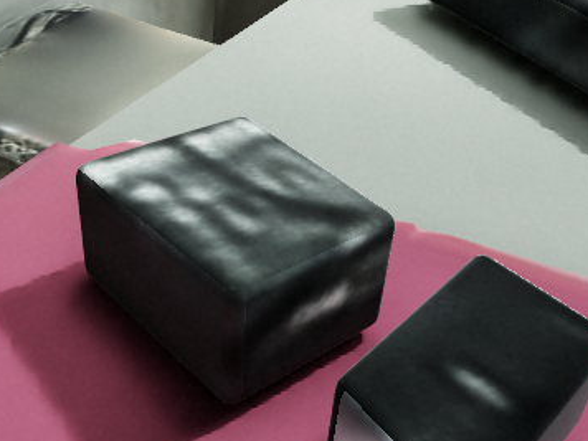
Prompt: Could you check if the spot at (177, 164) is closer to the camera than 0.4m? Answer yes or no.
Response: yes

Prompt: How far is the spot at (61, 232) from me, looking through this camera?
Response: approx. 0.228m

Prompt: What's the depth of the black power adapters near (217, 251) in this frame?
Response: approx. 0.165m

Prompt: Please report the distance between the lens and the spot at (578, 440).
Response: approx. 0.176m

Prompt: How far apart are the spot at (494, 94) and the black power adapters near (217, 251) in real space, point to point?
Response: approx. 0.226m

Prompt: How far back from the lens is the spot at (494, 94)?
Response: approx. 0.354m

Prompt: Ranking the spot at (344, 393) and the spot at (275, 63) by distance from the camera, which comes out farther?
Response: the spot at (275, 63)

Prompt: Compute the depth of the spot at (93, 71) in camera coordinates.
Response: approx. 1.087m

